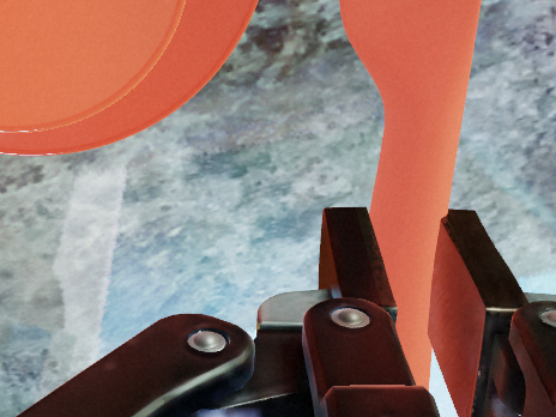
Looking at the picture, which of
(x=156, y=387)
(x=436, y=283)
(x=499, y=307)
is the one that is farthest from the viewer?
(x=436, y=283)

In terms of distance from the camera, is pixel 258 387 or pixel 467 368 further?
pixel 467 368

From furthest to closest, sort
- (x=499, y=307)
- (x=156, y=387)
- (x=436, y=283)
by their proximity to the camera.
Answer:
1. (x=436, y=283)
2. (x=499, y=307)
3. (x=156, y=387)

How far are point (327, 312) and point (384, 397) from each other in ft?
0.086

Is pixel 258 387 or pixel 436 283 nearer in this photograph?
pixel 258 387

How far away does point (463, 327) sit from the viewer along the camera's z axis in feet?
0.491

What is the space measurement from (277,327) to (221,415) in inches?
0.80

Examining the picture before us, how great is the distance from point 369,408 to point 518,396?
0.036 metres

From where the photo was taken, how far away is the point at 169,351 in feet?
0.391

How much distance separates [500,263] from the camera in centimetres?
15.2

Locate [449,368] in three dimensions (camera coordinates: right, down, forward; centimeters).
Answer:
(2.7, 2.5, 15.7)

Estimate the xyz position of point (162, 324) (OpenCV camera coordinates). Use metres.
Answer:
(-0.014, 0.014, 0.125)

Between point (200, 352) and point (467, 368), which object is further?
point (467, 368)

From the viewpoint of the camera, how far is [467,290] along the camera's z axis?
148 mm

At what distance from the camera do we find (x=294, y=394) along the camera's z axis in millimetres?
123

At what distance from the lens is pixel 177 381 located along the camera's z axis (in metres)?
0.113

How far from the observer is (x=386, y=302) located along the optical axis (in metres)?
0.138

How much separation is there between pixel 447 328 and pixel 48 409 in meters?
0.071

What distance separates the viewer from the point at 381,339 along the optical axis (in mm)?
124

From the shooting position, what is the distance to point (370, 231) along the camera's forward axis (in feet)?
0.524

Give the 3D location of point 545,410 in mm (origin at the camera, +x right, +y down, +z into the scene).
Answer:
(30, 23, 116)
